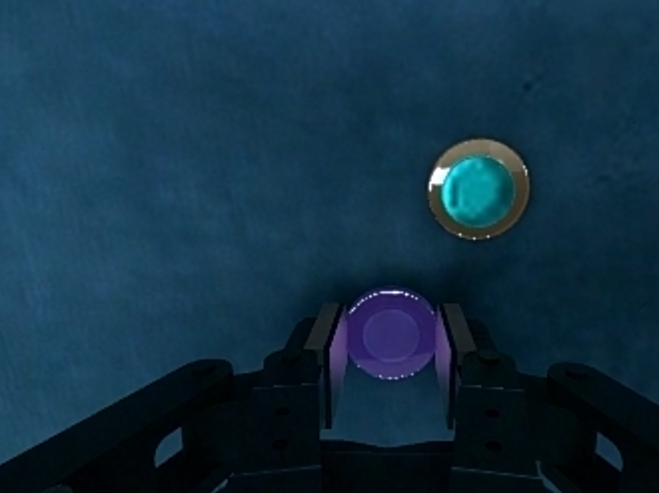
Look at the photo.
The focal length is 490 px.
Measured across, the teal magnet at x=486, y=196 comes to 2.1 centimeters.
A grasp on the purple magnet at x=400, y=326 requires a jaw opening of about 2.8 centimeters.
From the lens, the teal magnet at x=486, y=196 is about 14.0 centimeters away.
